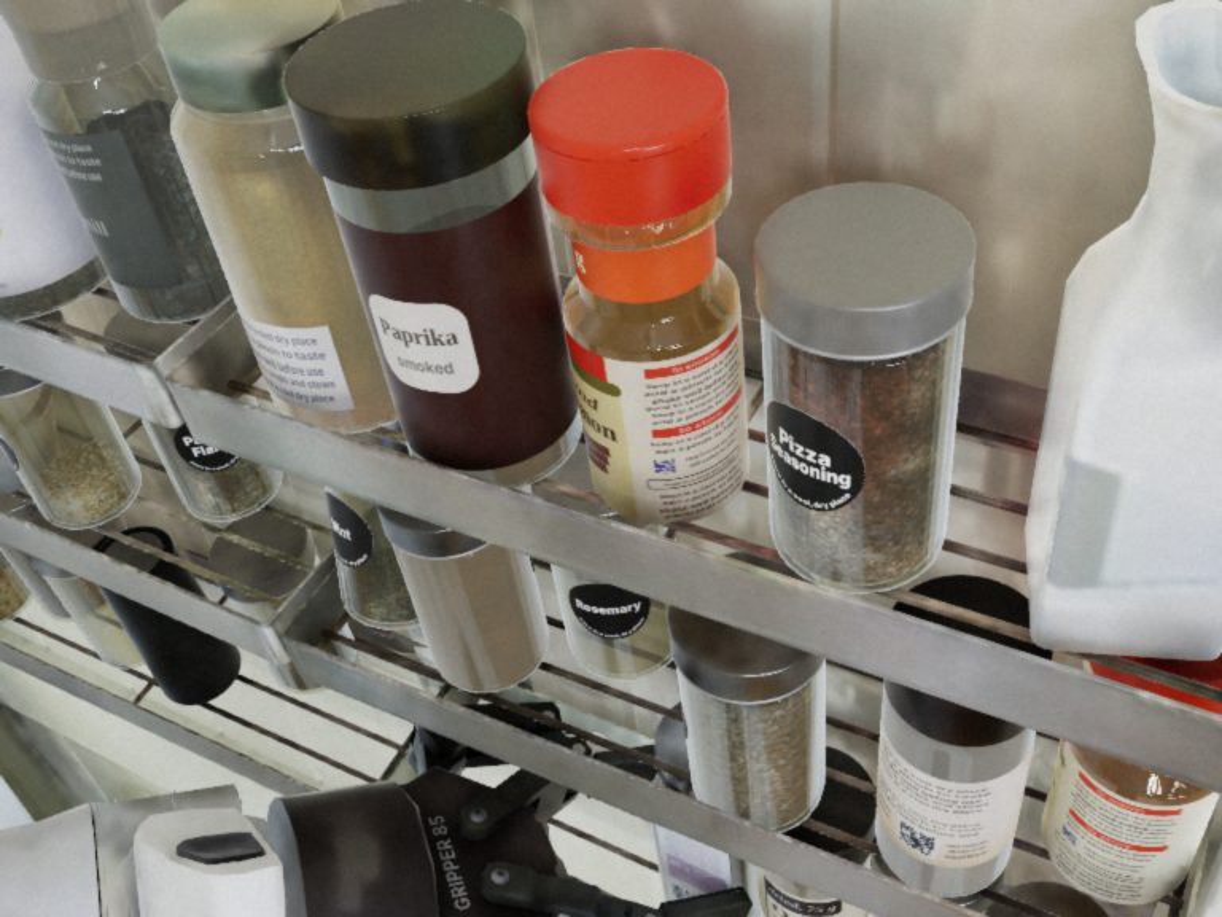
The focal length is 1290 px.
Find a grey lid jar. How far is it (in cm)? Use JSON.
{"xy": [847, 265], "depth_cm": 25.8}
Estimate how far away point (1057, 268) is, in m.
0.31
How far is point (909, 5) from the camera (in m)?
0.28
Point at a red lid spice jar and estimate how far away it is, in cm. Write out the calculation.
Position in the image: (665, 386)
Opposite edges: (576, 388), (744, 366)
Apparent span = √((744 - 576)² + (388 - 366)²) = 169 px
Physical span ≈ 4.2 cm
Distance = focal length · physical span / apparent span = 1290 · 4.2 / 169 = 32.1 cm
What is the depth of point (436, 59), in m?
0.28
